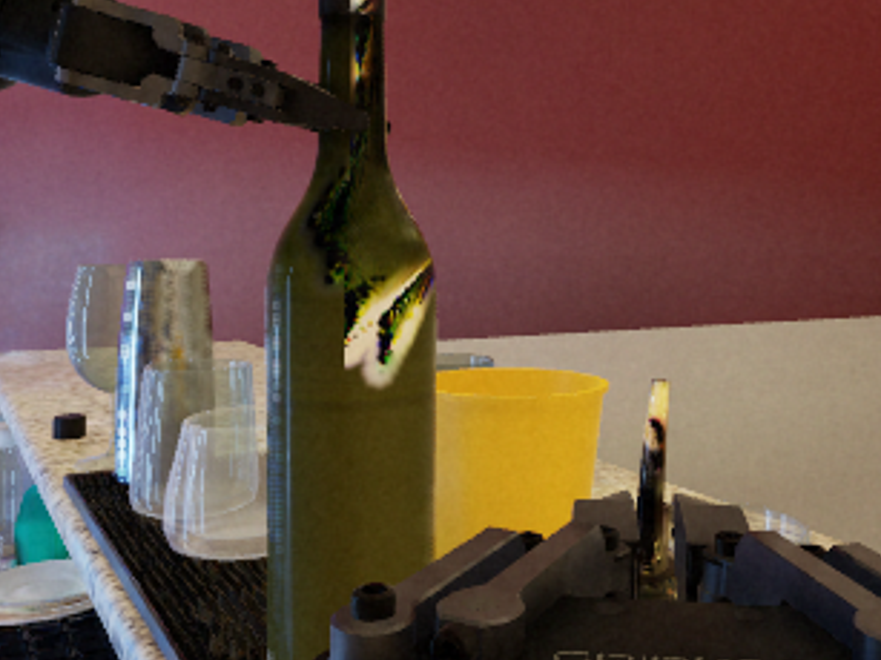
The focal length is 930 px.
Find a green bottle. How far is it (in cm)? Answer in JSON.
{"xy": [351, 251], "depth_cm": 36.1}
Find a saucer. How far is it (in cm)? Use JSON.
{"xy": [61, 578], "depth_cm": 122.7}
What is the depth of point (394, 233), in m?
0.37
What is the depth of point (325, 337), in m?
0.36
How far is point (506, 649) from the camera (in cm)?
11.3
